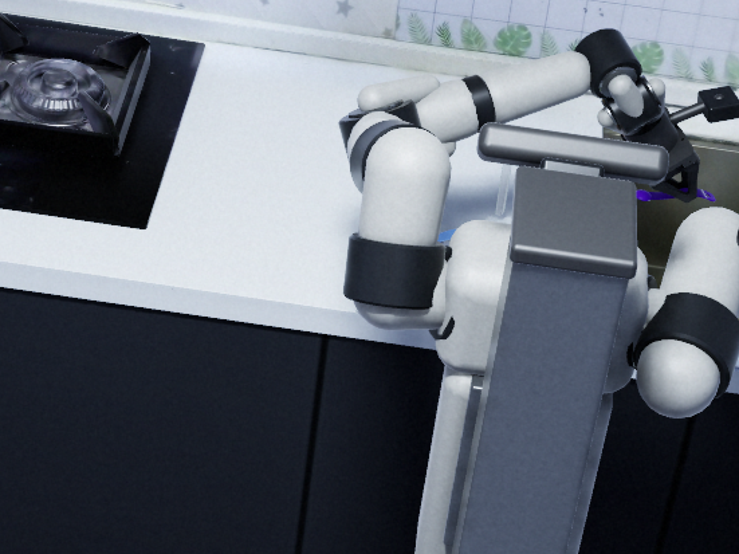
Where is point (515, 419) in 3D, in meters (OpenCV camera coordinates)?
(0.133, 0.129, 1.899)

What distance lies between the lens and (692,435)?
2.46m

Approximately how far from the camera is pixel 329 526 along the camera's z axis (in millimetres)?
2596

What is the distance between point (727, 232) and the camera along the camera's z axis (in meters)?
2.08

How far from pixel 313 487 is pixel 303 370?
179 mm

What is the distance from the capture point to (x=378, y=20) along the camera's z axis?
110.04 inches

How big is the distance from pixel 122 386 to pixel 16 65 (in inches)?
19.15

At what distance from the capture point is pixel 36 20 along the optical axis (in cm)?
279.9

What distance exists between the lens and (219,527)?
8.576 feet

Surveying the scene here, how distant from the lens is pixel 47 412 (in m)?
2.53

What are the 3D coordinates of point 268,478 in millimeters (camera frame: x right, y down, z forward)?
(-124, 247, 2561)

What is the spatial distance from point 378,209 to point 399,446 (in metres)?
0.58

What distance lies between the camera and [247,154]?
2.62m

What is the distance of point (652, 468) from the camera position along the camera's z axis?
8.198 ft

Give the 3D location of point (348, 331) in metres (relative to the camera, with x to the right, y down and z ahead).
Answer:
(-0.025, 0.064, 2.416)
